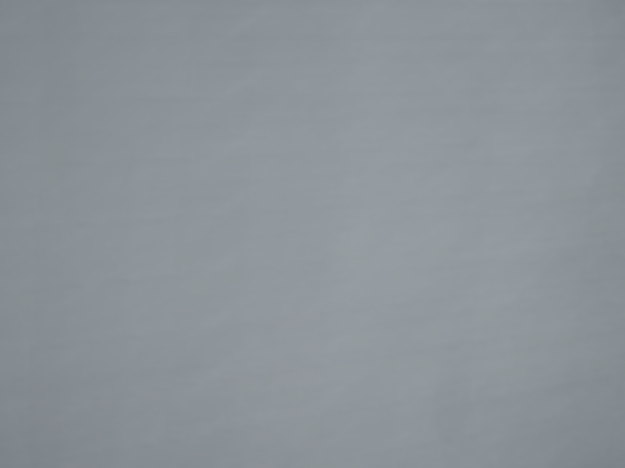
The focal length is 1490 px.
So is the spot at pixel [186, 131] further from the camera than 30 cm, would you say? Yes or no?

yes

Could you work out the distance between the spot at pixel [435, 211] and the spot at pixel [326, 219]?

5.6 cm

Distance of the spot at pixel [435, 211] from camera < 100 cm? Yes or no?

yes

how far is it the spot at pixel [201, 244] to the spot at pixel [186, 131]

4.6 cm

